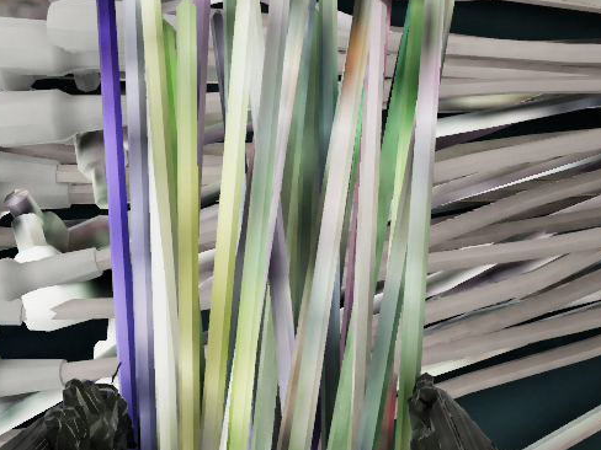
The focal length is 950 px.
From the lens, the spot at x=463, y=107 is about 167 mm away.
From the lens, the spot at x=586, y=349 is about 166 mm away.
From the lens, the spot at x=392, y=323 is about 103 mm away.
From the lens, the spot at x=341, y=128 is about 104 mm away.
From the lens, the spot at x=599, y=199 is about 161 mm away.
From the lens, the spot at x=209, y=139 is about 168 mm away.
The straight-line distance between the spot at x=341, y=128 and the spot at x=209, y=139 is 68 mm.
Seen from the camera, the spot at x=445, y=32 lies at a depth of 109 mm.
